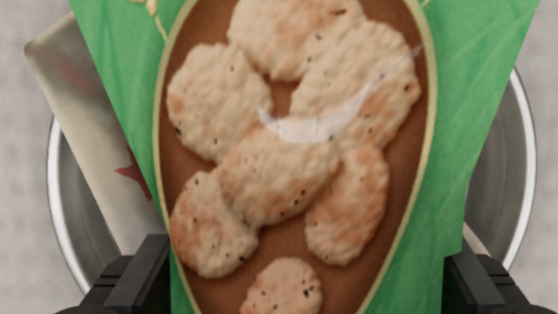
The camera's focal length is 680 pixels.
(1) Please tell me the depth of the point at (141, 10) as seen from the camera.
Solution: 119 millimeters.
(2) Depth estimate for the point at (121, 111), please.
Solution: 132 millimeters.
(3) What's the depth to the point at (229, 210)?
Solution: 126 millimeters.
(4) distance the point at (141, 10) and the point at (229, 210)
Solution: 39 millimeters.
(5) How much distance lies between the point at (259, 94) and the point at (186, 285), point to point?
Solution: 47 millimeters.
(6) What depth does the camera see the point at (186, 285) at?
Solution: 140 millimeters.
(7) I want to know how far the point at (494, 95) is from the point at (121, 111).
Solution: 71 millimeters.
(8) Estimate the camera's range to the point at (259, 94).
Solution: 114 millimeters.
